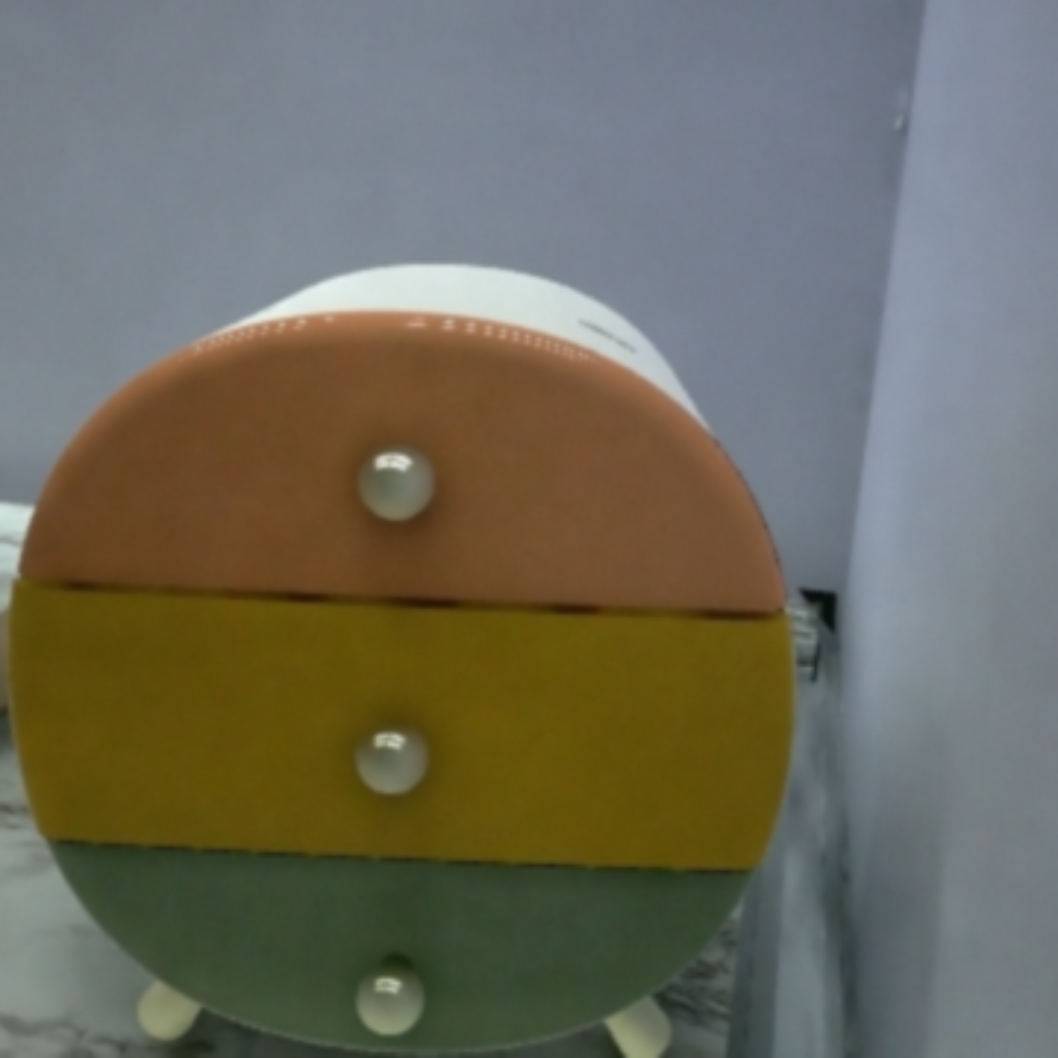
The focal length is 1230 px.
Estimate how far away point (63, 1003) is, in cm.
44.1
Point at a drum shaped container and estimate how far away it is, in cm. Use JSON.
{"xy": [360, 665], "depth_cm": 35.3}
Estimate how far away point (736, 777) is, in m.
0.364
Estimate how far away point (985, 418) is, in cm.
35.6
